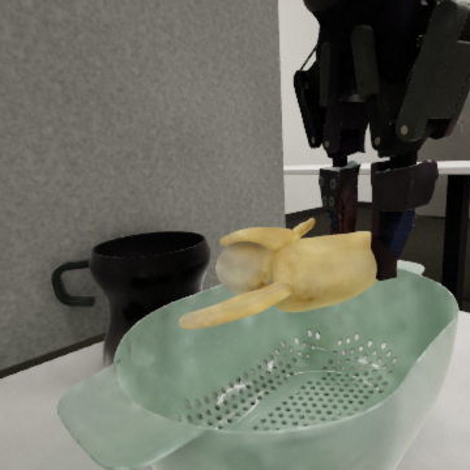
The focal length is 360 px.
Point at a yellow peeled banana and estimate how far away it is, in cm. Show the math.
Location: (320, 272)
Opposite edges: (266, 227), (280, 309)
Size in pixels = sqrt((280 - 266)**2 + (309 - 227)**2) = 83 px
Real size ~ 4.8 cm
Distance = focal length * real size / size in pixels = 360 * 4.8 / 83 = 20.8 cm
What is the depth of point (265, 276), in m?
0.20
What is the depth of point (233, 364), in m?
0.32
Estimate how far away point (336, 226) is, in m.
0.25
